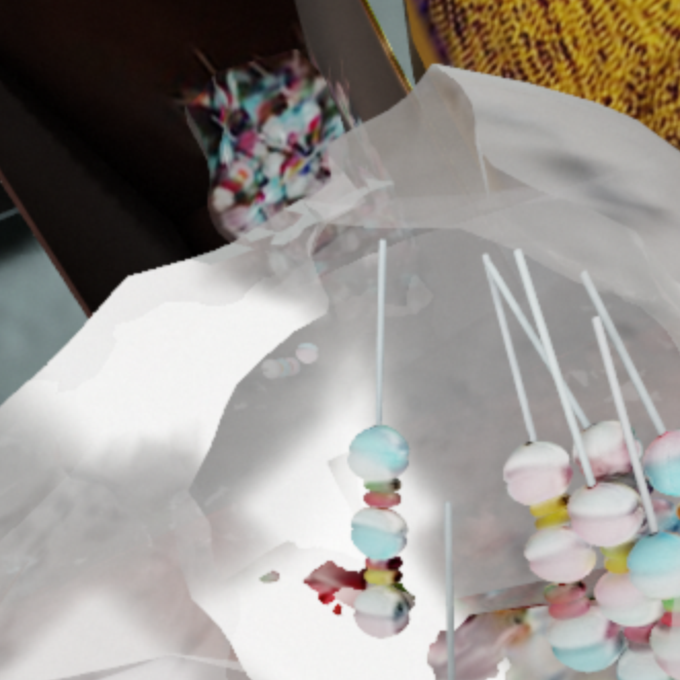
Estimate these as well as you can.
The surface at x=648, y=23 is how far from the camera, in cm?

about 68.2 cm

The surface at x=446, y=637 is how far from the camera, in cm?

about 18.7 cm

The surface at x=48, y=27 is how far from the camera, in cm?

about 65.4 cm

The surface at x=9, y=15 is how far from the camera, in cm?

about 63.1 cm

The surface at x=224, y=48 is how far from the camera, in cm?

about 76.0 cm

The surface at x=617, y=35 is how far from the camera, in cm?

about 68.3 cm

